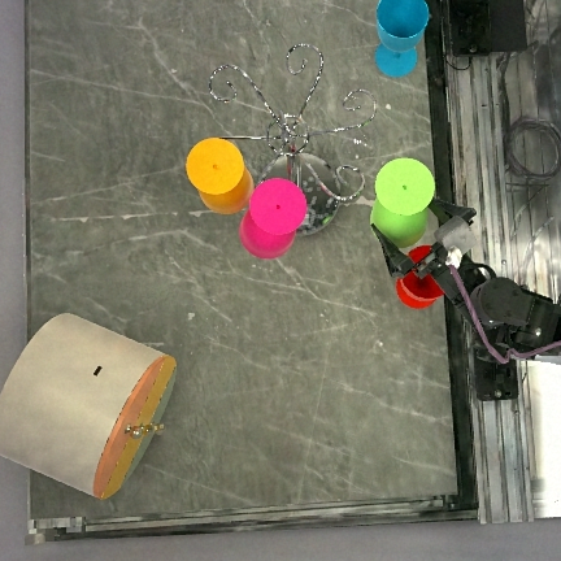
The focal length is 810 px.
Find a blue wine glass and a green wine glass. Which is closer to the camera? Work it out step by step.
Blue wine glass: pixel (396, 60), depth ≈ 145.5 cm
Green wine glass: pixel (395, 195), depth ≈ 103.0 cm
Compare the depths: 103.0 < 145.5
Closer to the camera: green wine glass
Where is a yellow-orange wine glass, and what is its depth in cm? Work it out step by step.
Position in the image: (211, 174)
Opposite edges: (196, 188), (243, 164)
Apparent size = √((243 - 196)² + (188 - 164)²) = 53 px
Physical size ≈ 7.0 cm
Distance from the camera = focal length · physical size / apparent size = 810 · 7.0 / 53 = 107.0 cm
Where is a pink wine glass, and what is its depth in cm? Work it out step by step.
Position in the image: (278, 231)
Opposite edges: (249, 207), (295, 229)
Apparent size = √((295 - 249)² + (229 - 207)²) = 51 px
Physical size ≈ 6.7 cm
Distance from the camera = focal length · physical size / apparent size = 810 · 6.7 / 51 = 106.4 cm
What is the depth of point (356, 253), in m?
1.41
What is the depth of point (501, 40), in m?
1.46
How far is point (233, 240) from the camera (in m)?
1.41
